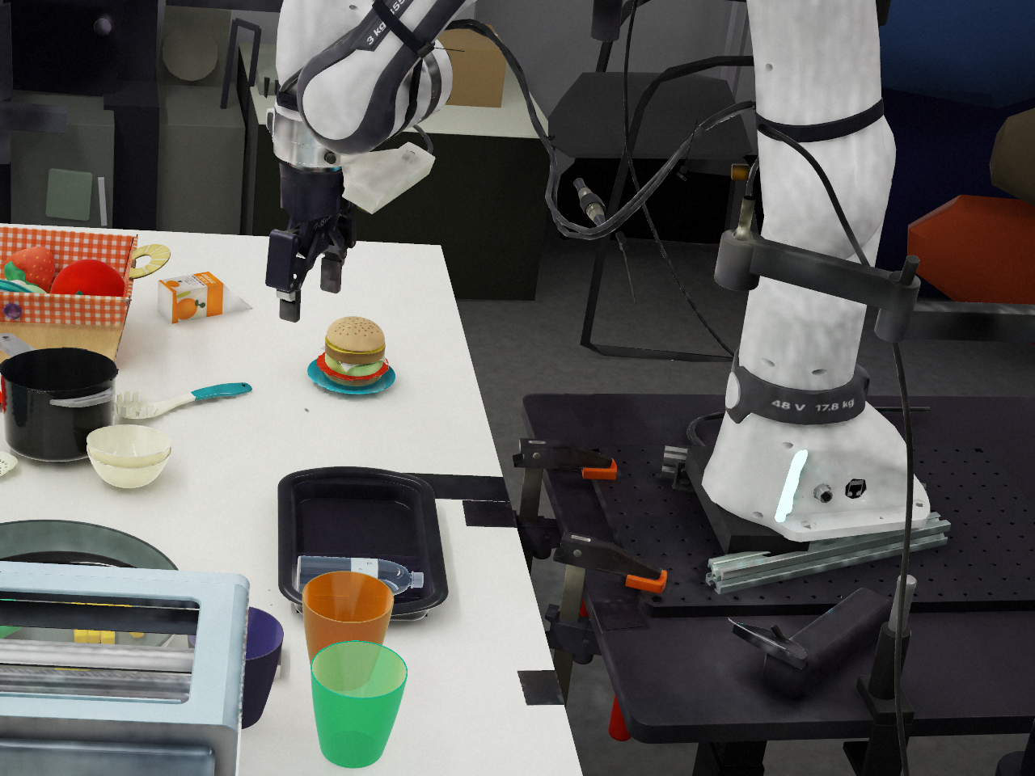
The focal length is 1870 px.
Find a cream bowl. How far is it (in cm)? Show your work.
Pixel: (124, 452)
Edge pixels: (88, 446), (170, 446)
Apparent size = 170 - 88 = 82 px
True size ~ 8.2 cm
Distance = focal length * true size / apparent size = 1870 * 8.2 / 82 = 187.0 cm
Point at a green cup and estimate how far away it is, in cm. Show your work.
Pixel: (359, 731)
Edge pixels: (359, 641), (359, 767)
Apparent size = 767 - 641 = 126 px
True size ~ 10.2 cm
Distance = focal length * true size / apparent size = 1870 * 10.2 / 126 = 151.4 cm
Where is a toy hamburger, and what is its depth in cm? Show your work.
Pixel: (361, 344)
Edge pixels: (344, 385), (368, 319)
Apparent size = sqrt((368 - 344)**2 + (385 - 319)**2) = 70 px
True size ~ 7.9 cm
Distance = focal length * true size / apparent size = 1870 * 7.9 / 70 = 211.0 cm
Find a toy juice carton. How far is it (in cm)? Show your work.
Pixel: (177, 294)
Edge pixels: (198, 273), (206, 316)
Apparent size = sqrt((206 - 198)**2 + (316 - 273)**2) = 44 px
True size ~ 5.4 cm
Distance = focal length * true size / apparent size = 1870 * 5.4 / 44 = 229.5 cm
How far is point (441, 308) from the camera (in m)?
2.326
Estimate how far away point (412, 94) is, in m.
1.764
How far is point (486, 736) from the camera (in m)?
1.580
